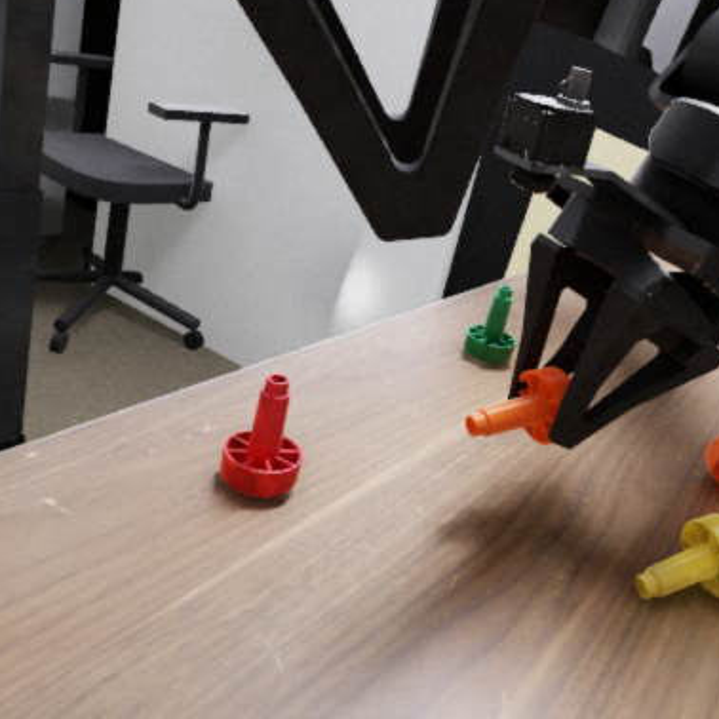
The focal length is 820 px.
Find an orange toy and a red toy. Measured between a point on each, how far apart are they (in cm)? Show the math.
Orange toy: at (539, 398), depth: about 36.2 cm
Red toy: at (267, 453), depth: about 34.3 cm
Offset in the image plane: about 11.8 cm
Depth offset = 36.2 - 34.3 = 1.9 cm
Total distance = sqrt(offset in the image plane^2 + depth offset^2) = sqrt(11.8^2 + 1.9^2) = 12.0 cm
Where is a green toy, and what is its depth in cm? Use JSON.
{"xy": [495, 347], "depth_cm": 52.7}
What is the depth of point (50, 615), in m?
0.261
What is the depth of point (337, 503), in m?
0.354
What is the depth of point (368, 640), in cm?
28.4
